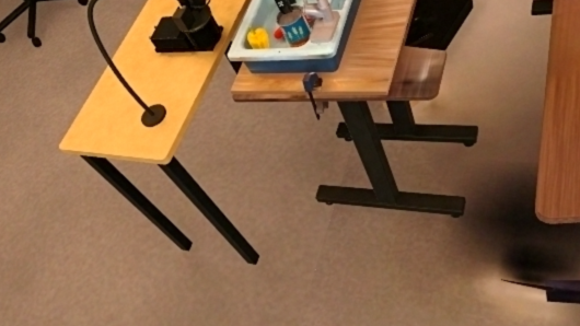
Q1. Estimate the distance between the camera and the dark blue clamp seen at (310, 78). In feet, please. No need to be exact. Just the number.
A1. 4

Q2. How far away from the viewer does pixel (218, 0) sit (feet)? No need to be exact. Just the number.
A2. 6

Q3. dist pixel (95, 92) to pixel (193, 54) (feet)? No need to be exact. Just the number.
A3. 1

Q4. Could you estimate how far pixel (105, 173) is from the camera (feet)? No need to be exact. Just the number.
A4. 5

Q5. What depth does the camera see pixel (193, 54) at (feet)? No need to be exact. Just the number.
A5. 5

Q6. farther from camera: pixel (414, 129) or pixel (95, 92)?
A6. pixel (414, 129)

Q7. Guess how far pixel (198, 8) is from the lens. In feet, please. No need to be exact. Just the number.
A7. 5

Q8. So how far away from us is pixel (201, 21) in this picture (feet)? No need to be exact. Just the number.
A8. 5

